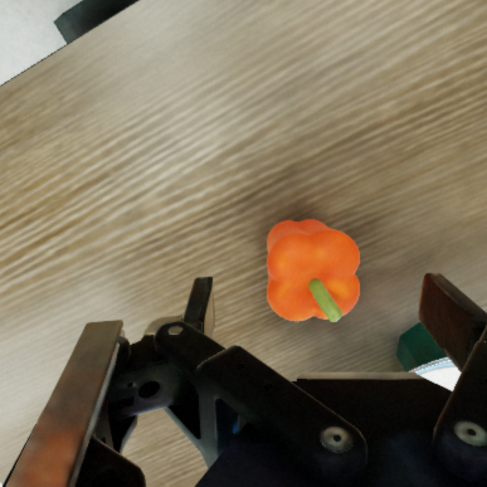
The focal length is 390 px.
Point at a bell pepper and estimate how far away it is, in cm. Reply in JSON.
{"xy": [306, 262], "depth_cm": 17.3}
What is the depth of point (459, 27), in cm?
19.5
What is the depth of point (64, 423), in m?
0.075
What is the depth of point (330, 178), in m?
0.218
